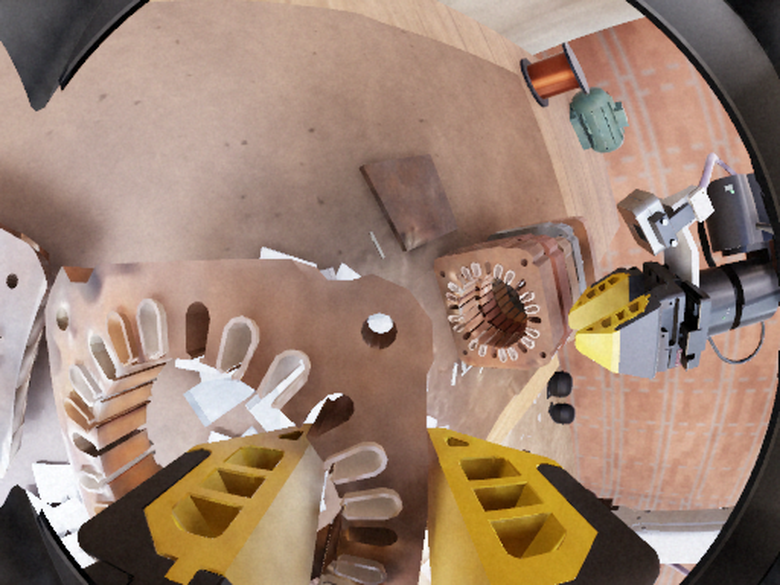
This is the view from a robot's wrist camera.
The left/right displacement of the flat brown plate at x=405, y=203 relative to the tool tip is 2 centimetres to the right.
Measured in the wrist cam image, the flat brown plate's vertical distance from the end effector's aim line is 4 centimetres up.
Only counting the approach direction, the flat brown plate is forward of the fingertip plane by 24 centimetres.
